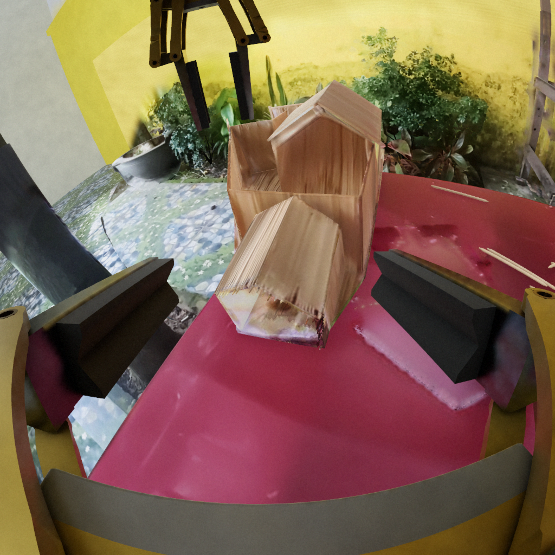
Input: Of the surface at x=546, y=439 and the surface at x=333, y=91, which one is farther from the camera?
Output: The surface at x=333, y=91
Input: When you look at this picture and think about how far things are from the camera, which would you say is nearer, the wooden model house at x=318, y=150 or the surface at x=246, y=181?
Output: The wooden model house at x=318, y=150
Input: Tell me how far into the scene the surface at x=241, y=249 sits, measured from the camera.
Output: Around 155 mm
